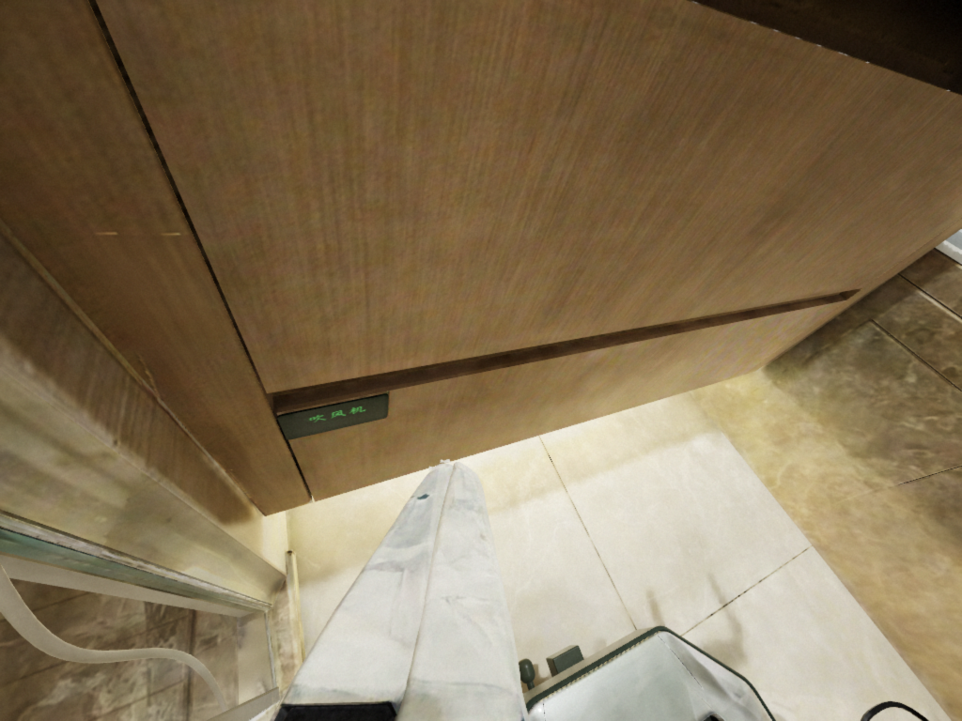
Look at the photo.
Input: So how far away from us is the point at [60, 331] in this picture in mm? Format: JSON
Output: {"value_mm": 181}
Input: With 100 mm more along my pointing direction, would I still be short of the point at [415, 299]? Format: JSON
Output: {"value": true}
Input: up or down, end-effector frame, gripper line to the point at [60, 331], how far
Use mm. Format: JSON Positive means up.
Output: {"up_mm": 27}
